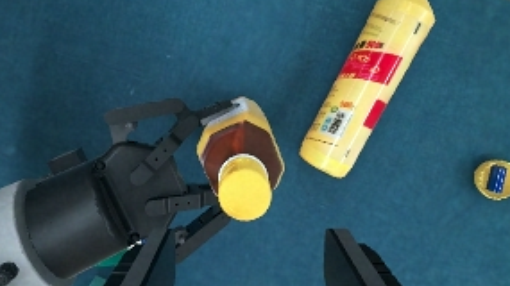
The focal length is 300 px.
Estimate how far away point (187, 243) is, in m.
0.244
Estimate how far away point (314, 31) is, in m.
0.345
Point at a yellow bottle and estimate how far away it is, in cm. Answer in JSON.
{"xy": [414, 16], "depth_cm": 28.6}
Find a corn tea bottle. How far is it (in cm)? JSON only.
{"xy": [237, 133], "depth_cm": 19.4}
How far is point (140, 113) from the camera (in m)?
0.229
